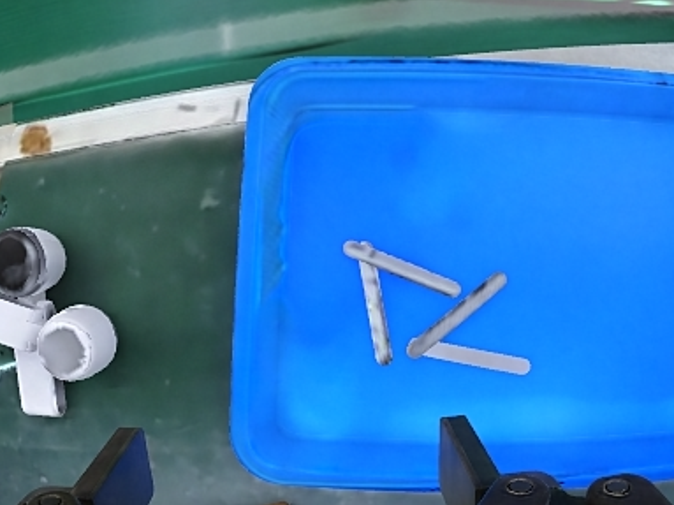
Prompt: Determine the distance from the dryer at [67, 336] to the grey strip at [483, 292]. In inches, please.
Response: 13.0

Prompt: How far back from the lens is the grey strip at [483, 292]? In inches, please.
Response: 17.9

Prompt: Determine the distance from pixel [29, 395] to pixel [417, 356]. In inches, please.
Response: 13.3

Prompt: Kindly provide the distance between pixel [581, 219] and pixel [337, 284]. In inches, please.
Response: 8.3

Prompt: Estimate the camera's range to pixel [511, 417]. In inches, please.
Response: 17.6

